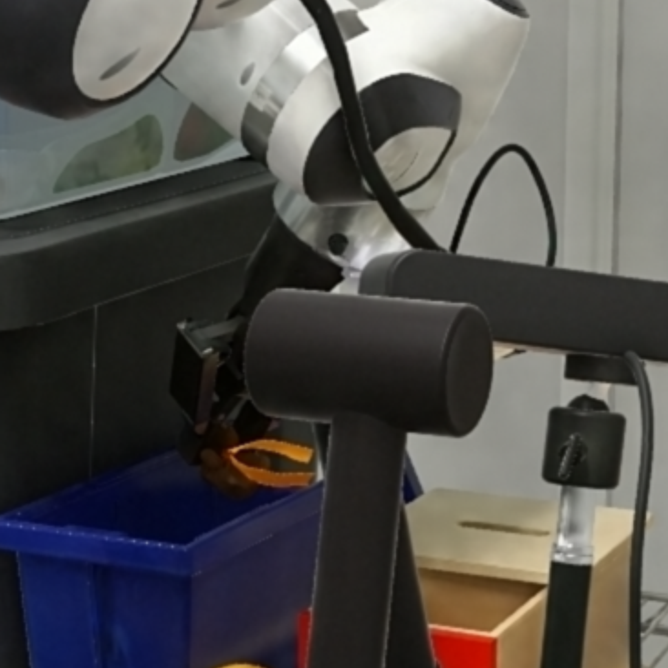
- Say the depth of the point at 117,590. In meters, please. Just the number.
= 1.23
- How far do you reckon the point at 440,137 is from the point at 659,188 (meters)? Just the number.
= 0.91
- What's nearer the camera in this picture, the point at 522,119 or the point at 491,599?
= point at 491,599
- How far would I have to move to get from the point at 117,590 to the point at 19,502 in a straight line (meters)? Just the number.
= 0.09
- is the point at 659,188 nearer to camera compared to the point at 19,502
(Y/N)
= N
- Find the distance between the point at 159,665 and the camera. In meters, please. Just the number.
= 1.23
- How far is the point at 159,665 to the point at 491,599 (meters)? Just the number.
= 0.20
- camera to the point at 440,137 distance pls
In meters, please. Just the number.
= 1.16
